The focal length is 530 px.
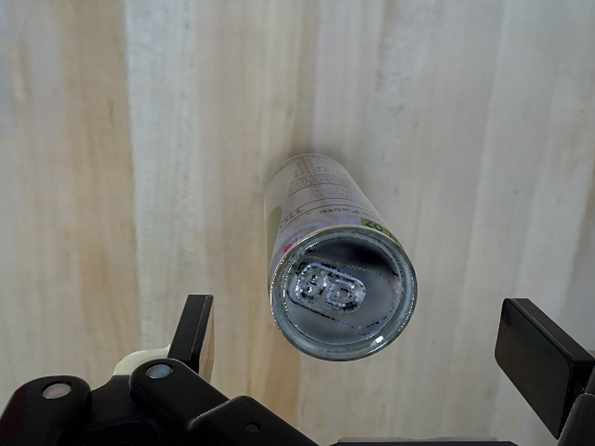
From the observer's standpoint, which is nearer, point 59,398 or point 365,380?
point 59,398

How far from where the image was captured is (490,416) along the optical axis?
369 millimetres

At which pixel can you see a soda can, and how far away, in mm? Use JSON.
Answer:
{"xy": [323, 293], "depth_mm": 183}

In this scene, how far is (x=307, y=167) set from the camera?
26.3 centimetres

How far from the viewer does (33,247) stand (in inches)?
12.17

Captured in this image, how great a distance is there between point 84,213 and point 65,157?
0.033m

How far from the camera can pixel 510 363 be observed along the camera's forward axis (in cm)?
15.2

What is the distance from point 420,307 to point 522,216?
3.30 inches

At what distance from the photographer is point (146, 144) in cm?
29.6

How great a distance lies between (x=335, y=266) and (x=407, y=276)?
2.6cm

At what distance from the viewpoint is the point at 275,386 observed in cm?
34.9

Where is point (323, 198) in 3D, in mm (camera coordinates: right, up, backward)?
(10, 10, -207)

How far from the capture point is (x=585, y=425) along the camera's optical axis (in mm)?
90

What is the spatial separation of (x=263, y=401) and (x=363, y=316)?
19.0 centimetres

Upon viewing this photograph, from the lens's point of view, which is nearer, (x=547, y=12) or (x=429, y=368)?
(x=547, y=12)

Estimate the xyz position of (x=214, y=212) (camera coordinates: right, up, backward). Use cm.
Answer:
(-4.9, 0.6, -31.0)

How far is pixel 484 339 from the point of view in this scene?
350mm

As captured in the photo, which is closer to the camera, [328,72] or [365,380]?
[328,72]
